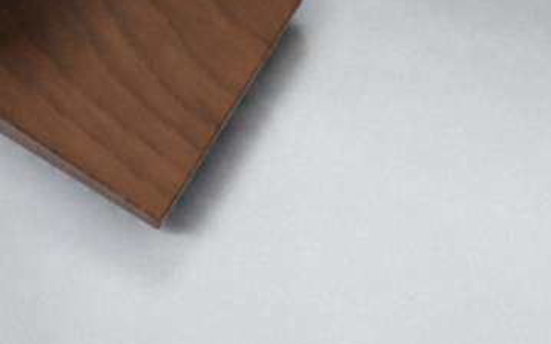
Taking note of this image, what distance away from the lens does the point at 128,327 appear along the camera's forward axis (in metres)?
0.135

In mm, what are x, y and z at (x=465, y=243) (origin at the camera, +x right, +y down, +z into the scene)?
(27, 10, 146)

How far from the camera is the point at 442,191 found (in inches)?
5.82

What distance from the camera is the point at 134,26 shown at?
0.440ft

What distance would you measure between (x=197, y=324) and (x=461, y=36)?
2.33 inches

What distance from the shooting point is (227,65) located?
13.7cm

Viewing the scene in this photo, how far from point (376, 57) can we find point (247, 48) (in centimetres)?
2.3

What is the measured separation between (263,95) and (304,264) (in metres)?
0.025

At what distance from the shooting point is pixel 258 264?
0.461 feet

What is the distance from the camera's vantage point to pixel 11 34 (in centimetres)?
12.9

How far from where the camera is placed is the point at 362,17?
5.99 inches

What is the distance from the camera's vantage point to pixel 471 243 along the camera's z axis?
14.7 centimetres

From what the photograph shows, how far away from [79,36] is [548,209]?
72 mm

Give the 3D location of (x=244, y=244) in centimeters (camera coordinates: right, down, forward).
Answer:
(-0.4, 1.0, 14.1)

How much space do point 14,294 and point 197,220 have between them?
1.07 inches

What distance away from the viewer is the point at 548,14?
15.7cm

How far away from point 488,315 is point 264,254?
3.3cm

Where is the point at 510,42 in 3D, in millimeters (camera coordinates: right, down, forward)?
(35, -19, 155)
